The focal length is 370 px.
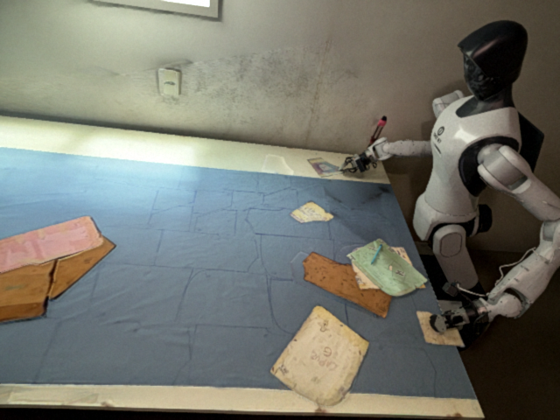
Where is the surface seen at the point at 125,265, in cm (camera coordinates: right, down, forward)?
(-55.1, 19.8, 132.8)

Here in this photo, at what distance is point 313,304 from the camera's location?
1.32m

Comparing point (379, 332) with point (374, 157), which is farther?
point (374, 157)

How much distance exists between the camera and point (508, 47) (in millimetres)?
1176

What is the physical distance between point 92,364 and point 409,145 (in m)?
1.60

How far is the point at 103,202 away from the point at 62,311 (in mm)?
516

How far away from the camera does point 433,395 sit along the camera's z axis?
3.726 feet

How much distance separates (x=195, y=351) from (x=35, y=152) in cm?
126.2

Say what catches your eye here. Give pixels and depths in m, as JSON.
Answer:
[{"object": "blue fabric sheet", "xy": [185, 267], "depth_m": 1.360}]

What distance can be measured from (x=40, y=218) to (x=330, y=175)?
129.6 cm

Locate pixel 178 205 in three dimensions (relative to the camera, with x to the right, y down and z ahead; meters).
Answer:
(-0.438, -0.021, 1.597)

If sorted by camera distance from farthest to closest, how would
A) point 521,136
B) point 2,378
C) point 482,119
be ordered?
point 521,136 → point 482,119 → point 2,378

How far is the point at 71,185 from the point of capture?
159.1 centimetres

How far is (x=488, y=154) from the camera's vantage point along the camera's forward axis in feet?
4.23

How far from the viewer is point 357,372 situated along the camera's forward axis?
3.795 feet

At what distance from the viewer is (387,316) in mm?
1327

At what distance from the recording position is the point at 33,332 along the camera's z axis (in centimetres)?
110.4

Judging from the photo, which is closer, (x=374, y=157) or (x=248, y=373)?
(x=248, y=373)
